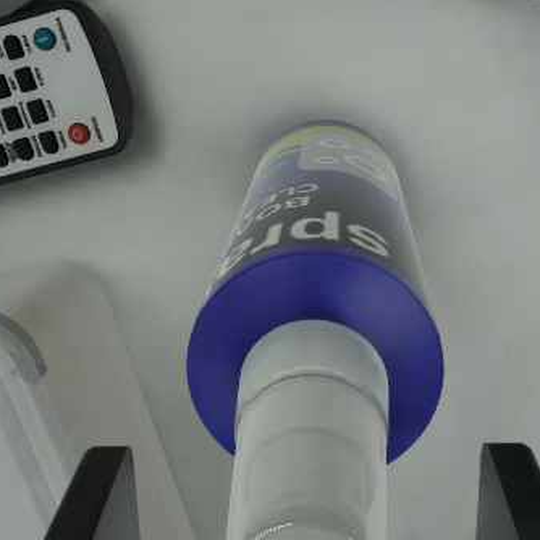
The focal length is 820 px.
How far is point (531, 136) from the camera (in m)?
0.284
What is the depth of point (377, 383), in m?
0.143
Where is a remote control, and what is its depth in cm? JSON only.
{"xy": [29, 125], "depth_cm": 26.5}
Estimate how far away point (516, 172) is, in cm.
28.8
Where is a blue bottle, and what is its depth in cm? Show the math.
Location: (307, 225)
Edge pixels: (210, 283), (428, 296)
Span in pixels = √((428 - 210)² + (296 - 283)²) = 218 px
Real span ≈ 4.3 cm
Distance = focal length × real span / span in pixels = 820 × 4.3 / 218 = 16.2 cm
